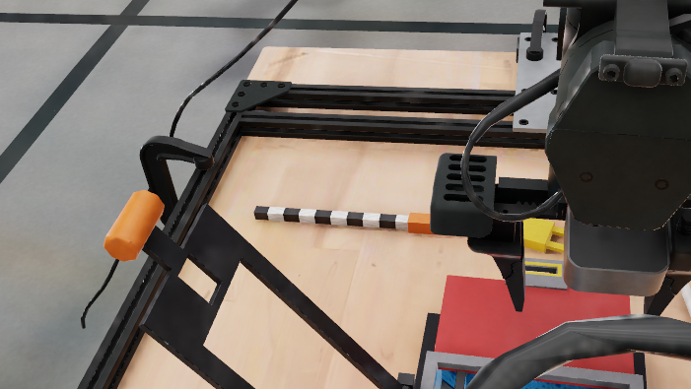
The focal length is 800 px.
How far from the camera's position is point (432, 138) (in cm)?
80.8

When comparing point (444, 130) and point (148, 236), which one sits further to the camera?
point (444, 130)

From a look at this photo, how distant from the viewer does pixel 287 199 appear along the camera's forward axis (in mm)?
766

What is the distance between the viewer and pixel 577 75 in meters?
0.297

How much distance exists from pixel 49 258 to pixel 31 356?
0.311 metres

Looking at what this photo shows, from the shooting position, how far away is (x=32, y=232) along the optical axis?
2067 mm

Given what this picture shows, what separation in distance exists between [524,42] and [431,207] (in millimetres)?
526

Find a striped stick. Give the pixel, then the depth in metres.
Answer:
(368, 219), 0.716 metres

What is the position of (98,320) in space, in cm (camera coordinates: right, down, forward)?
(-56.0, 28.6, 181.1)

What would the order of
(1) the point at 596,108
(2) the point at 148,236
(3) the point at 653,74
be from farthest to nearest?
(2) the point at 148,236 → (1) the point at 596,108 → (3) the point at 653,74

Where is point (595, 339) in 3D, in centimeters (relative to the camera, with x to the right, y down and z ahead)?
(3.9, 2.3, 12.4)

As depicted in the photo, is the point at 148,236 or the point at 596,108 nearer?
the point at 596,108

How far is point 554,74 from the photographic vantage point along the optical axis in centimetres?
35.0

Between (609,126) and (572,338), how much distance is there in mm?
182

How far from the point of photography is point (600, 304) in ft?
1.753

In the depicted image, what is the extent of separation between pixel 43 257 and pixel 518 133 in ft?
5.038

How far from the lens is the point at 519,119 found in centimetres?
78.5

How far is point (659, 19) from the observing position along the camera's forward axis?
0.296 m
